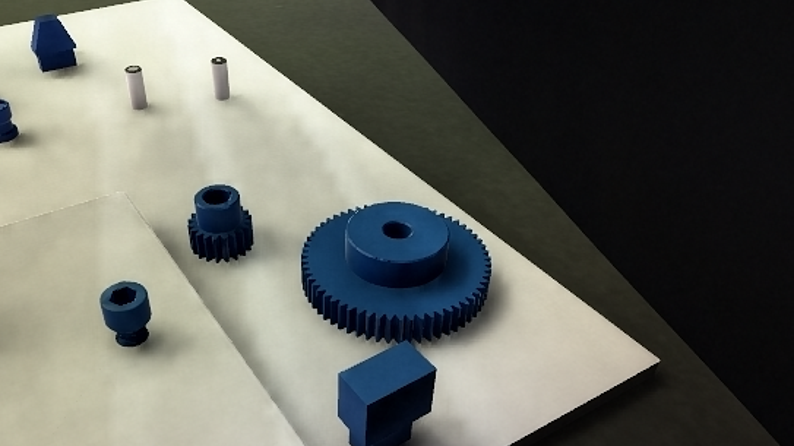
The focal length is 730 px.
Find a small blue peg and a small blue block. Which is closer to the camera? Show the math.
Small blue peg: pixel (123, 301), depth ≈ 20.2 cm
Small blue block: pixel (54, 38), depth ≈ 37.0 cm
Depths: 20.2 < 37.0
Answer: small blue peg
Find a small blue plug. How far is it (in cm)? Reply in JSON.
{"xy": [0, 108], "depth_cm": 31.3}
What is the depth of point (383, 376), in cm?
17.7
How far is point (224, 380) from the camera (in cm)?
19.2
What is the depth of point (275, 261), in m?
0.254
